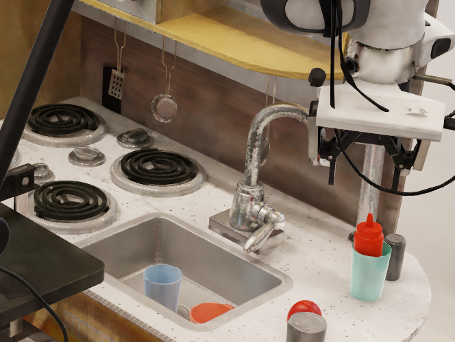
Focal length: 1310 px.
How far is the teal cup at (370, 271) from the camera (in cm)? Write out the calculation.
Real span ~ 4.3 cm
Edges: (350, 270), (386, 272)
Apparent span = sqrt((386 - 350)**2 + (272 - 270)**2) = 36 px
Distance = focal length * real span / apparent span = 1310 * 4.3 / 36 = 156.5 cm
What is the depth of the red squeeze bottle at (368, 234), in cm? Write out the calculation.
Real span ~ 3.5 cm
Edges: (354, 233), (383, 235)
Apparent span = sqrt((383 - 354)**2 + (235 - 233)**2) = 29 px
Distance = focal length * real span / apparent span = 1310 * 3.5 / 29 = 158.1 cm
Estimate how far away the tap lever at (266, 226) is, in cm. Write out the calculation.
Real span ~ 6.0 cm
Edges: (255, 250), (275, 210)
Apparent span = sqrt((275 - 255)**2 + (250 - 210)**2) = 45 px
Distance = focal length * real span / apparent span = 1310 * 6.0 / 45 = 174.7 cm
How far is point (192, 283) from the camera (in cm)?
173.7
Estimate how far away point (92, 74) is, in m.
2.043
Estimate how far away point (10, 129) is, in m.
0.954
